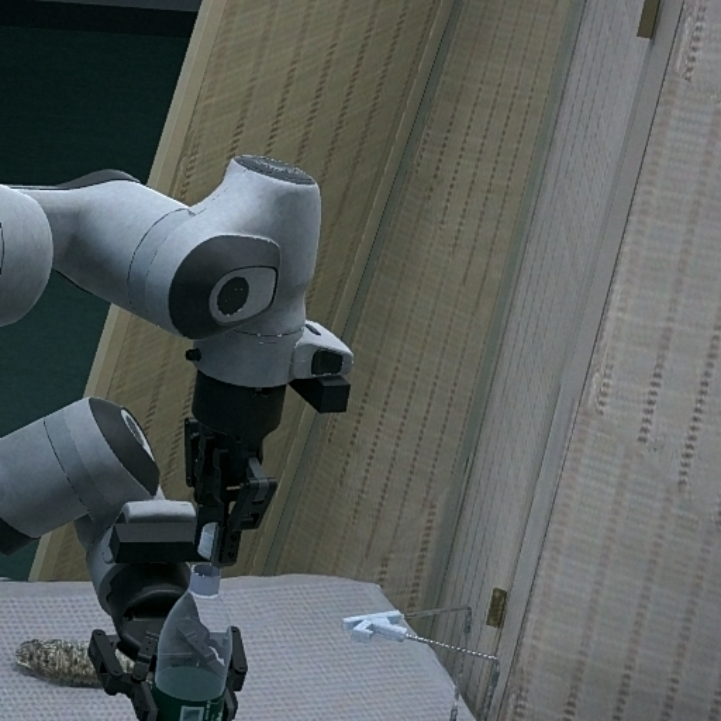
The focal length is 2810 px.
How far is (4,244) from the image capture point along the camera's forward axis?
6.475 feet

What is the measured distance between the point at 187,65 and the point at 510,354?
1.669ft

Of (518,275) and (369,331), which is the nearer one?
(518,275)

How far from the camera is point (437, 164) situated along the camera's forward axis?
11.883ft

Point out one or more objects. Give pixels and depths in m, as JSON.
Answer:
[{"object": "clear plastic water bottle", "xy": [178, 675], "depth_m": 2.382}, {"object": "metal wire rack", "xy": [361, 624], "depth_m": 2.830}]

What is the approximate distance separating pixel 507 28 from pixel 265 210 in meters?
1.306

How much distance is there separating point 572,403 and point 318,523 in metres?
0.943

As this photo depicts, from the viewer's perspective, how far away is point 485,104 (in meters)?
3.495

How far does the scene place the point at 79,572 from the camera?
3.630 m

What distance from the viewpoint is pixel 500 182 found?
3.415m

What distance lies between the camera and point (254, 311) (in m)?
2.206

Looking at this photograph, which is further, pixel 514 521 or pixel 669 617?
pixel 514 521

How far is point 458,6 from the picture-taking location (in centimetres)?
363.2

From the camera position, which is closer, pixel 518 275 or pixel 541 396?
pixel 541 396

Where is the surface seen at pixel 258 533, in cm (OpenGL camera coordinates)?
(-14.2, -24.1, -391.6)

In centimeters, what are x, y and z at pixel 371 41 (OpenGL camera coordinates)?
(1.3, 40.4, -355.4)

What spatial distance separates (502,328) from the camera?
11.018ft

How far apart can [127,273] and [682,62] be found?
32.19 inches
